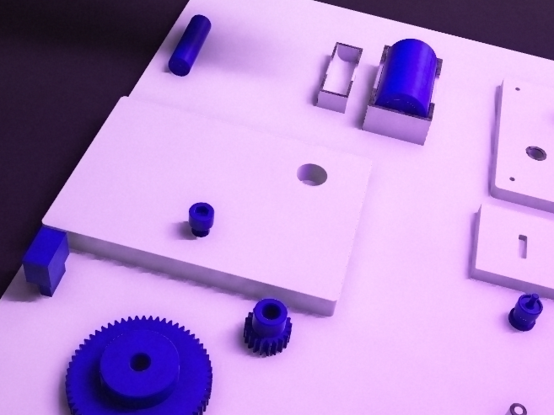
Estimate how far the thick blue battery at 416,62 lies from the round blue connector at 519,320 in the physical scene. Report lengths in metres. 0.177 meters
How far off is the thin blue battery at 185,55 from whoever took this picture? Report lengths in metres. 0.487 meters
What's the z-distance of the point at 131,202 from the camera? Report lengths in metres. 0.400 meters
